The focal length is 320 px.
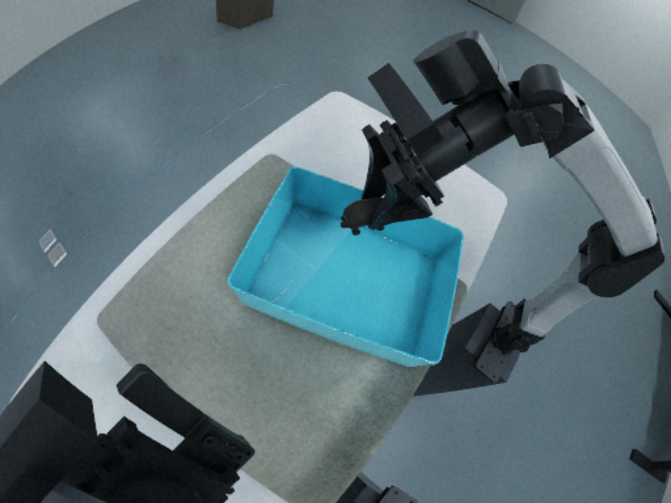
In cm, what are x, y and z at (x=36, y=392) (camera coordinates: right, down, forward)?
(-9.5, 4.5, 6.2)

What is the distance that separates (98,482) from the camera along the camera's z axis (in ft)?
0.318

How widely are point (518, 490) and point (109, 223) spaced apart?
7.495ft

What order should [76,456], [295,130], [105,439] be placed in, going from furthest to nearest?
[295,130]
[105,439]
[76,456]

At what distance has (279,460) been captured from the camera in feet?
1.318

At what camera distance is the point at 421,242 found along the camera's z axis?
577 millimetres

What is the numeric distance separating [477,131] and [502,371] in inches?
22.12

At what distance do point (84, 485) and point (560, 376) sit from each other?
5.881 ft

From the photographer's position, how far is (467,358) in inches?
26.53

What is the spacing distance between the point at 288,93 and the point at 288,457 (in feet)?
6.495

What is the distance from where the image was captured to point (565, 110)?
8.23 inches

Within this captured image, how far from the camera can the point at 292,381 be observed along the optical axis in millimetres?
461

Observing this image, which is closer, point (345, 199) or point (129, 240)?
point (345, 199)

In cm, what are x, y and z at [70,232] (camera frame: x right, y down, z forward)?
(-134.0, -9.6, 122.5)

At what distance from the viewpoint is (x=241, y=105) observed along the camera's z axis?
69.24 inches

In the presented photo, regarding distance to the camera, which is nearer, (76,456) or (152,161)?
(76,456)

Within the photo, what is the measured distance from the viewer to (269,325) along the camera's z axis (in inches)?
19.55

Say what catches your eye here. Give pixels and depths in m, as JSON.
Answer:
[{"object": "blue box", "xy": [325, 286], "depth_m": 0.539}, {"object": "dark toy animal", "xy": [354, 215], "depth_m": 0.382}]
